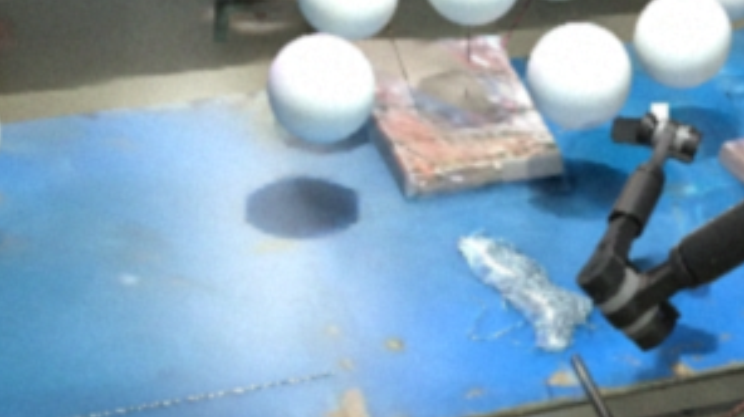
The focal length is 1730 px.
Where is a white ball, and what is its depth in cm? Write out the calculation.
Location: (576, 86)
Endpoints: (578, 23), (578, 129)
Apparent size = 129 − 23 = 106 px
True size ≈ 19.6 cm
Depth = focal length × true size / apparent size = 1730 × 19.6 / 106 = 319.9 cm
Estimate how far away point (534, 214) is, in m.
3.423
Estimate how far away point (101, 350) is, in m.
3.013
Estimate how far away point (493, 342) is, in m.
3.077
